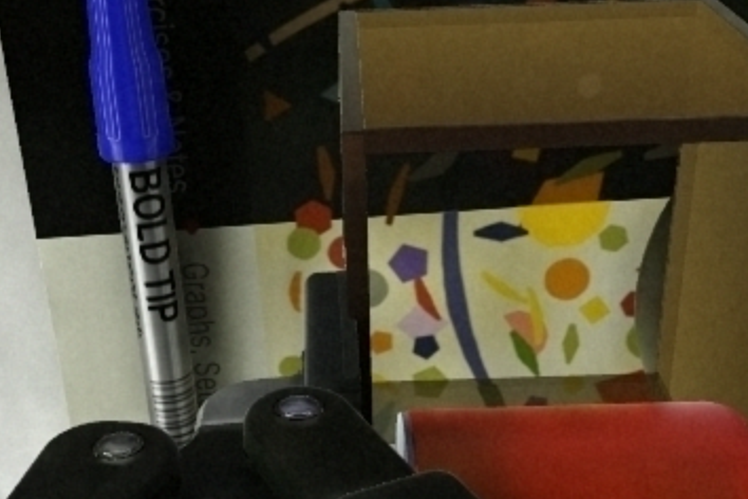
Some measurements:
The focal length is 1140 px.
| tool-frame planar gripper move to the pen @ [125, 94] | 8.3 cm to the left / 0.1 cm up |
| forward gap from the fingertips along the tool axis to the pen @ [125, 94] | 12.4 cm |
